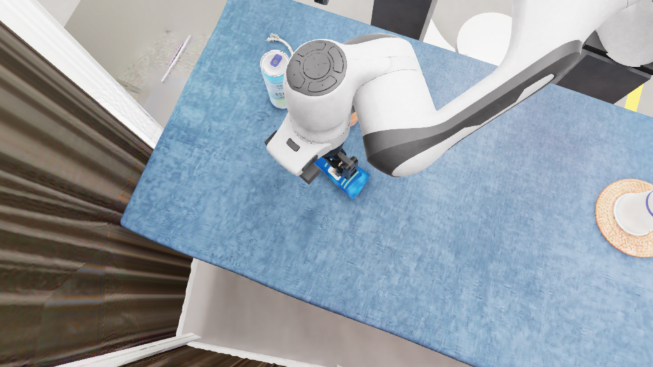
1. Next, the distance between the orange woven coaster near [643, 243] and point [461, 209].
Approx. 35.0 cm
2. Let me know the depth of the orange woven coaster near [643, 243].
Approx. 84.0 cm
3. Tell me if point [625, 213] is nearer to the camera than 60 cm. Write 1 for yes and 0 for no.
0
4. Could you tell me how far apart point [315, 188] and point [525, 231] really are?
Approx. 42.3 cm
